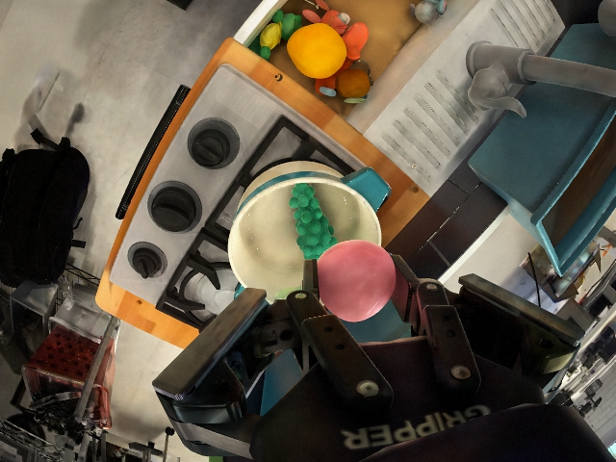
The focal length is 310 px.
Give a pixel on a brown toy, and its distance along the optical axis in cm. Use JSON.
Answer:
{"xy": [347, 88], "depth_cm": 31.9}

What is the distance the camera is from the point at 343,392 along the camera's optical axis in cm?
6.6

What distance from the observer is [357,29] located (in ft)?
0.957

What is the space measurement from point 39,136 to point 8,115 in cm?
18.6

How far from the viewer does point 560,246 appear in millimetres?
216

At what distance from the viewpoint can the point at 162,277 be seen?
0.331 m

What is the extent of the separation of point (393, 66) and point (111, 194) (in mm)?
909

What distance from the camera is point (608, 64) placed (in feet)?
0.465

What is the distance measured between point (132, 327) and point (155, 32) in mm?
1145

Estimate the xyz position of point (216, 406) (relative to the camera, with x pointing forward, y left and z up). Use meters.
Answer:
(0.065, 0.023, -0.044)

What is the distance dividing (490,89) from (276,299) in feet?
0.850

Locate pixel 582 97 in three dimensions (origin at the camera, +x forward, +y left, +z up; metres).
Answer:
(0.164, -0.230, 0.112)

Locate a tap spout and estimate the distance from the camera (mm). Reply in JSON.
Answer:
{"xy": [577, 71], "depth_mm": 140}

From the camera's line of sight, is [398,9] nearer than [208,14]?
Yes

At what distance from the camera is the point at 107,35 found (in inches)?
23.75

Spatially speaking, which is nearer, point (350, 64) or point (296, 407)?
point (296, 407)

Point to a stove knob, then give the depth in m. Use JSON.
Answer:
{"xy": [141, 262], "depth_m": 0.293}

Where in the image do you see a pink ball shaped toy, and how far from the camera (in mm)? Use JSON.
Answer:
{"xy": [360, 284], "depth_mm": 134}

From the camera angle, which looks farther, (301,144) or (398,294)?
(301,144)

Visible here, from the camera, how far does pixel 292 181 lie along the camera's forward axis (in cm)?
20.8

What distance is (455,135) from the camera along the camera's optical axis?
30.4 centimetres
